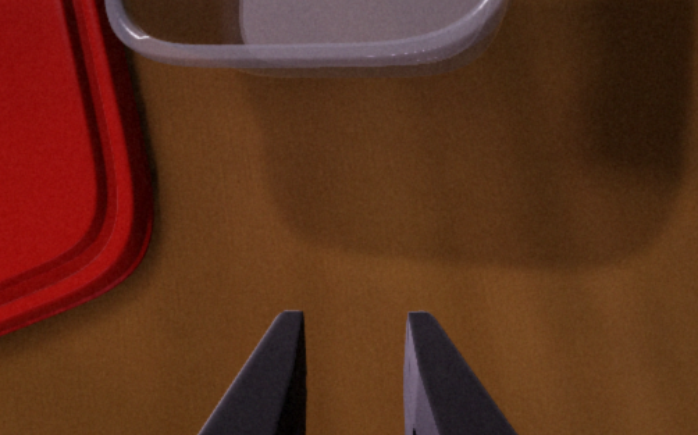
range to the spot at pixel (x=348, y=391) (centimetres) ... 22.3
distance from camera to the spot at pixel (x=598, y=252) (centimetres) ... 20.7
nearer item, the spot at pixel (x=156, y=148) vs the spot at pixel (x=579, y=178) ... spot at pixel (x=579, y=178)
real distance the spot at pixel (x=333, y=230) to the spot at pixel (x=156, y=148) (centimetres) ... 7.0
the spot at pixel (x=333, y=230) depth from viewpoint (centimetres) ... 23.4
